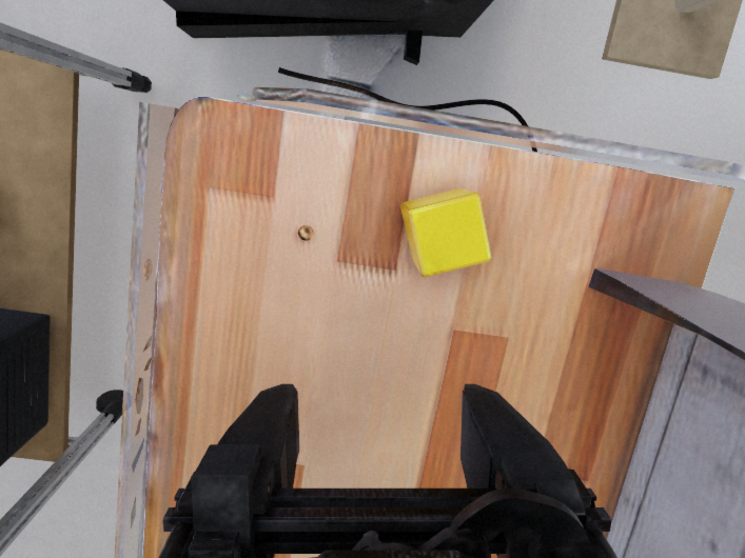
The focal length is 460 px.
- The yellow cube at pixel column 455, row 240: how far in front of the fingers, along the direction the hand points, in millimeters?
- 46mm
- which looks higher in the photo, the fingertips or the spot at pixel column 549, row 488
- The fingertips
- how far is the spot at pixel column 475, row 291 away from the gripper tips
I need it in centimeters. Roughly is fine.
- 9cm
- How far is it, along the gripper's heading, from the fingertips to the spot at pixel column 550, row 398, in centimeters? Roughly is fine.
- 8cm
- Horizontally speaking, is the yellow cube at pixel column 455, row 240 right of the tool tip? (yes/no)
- Yes
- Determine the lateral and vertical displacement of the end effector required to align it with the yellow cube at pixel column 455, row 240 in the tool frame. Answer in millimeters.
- Right: 32mm, up: 49mm
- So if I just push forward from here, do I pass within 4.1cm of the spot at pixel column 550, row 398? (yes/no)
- No
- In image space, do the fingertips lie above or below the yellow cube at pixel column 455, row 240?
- Below
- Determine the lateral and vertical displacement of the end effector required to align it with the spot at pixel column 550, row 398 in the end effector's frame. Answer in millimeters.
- Right: 90mm, down: 39mm
